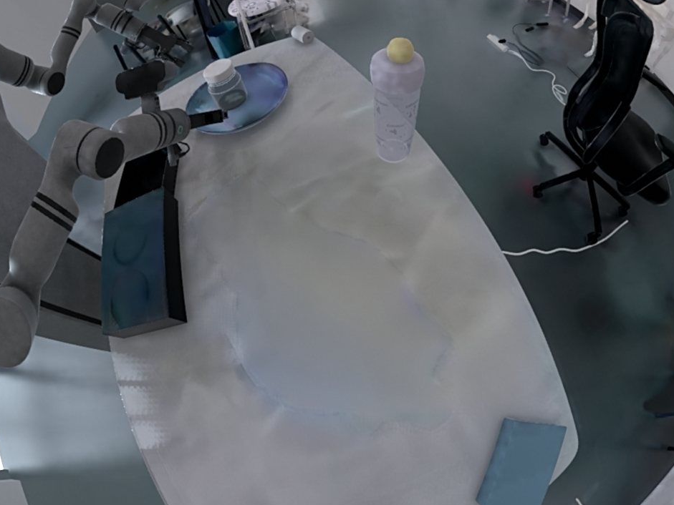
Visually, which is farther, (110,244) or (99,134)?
(110,244)

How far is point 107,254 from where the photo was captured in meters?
0.457

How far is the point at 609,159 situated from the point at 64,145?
149.1 centimetres

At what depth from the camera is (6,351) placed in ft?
0.488

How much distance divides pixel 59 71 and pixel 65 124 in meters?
0.470

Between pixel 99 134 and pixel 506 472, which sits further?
pixel 506 472

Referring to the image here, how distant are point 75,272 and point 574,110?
1.746 m

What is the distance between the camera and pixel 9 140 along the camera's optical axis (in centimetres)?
26.9

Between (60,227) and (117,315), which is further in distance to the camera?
(117,315)

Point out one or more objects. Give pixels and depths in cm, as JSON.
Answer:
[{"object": "black office chair", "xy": [609, 125], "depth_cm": 71.5}, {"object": "water bottle", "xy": [397, 110], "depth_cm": 40.2}, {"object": "light blue block", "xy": [538, 442], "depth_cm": 30.2}, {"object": "wooden chair", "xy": [258, 1], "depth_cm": 149.5}, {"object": "clear jar", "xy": [223, 96], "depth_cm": 58.3}, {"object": "teal box", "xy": [138, 264], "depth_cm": 44.2}]

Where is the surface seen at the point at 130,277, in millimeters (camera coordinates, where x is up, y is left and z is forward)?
(-43, 346, 436)

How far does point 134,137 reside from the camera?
0.295 meters

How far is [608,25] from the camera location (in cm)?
49.5

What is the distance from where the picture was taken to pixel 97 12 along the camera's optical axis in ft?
1.378

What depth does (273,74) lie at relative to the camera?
2.112 feet

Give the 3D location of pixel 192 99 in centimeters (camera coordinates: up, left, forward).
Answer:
(37.1, 35.5, 63.3)

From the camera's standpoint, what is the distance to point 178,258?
494 millimetres

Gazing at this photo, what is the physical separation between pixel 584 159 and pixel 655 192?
37.5 centimetres
